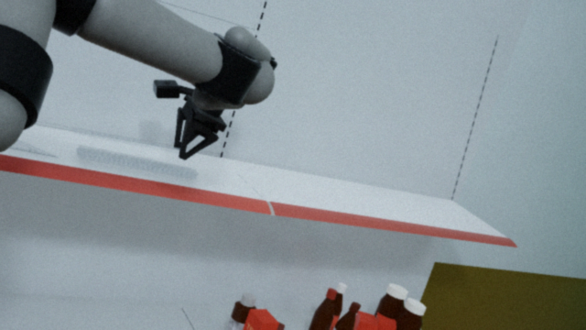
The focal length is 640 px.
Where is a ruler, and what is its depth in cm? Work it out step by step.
Position in the image: (184, 170)
Edge pixels: (79, 147), (197, 172)
Size in pixels = √((197 - 79)² + (172 - 147)²) = 121 px
True size ≈ 22.3 cm
Distance from the camera = focal length × true size / size in pixels = 640 × 22.3 / 121 = 118.0 cm
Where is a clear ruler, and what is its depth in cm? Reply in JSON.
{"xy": [152, 145], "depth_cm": 119.9}
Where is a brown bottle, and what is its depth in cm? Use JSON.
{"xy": [323, 319], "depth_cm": 151.3}
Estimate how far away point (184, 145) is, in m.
1.188
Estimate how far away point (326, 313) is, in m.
1.515
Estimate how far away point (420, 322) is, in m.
1.545
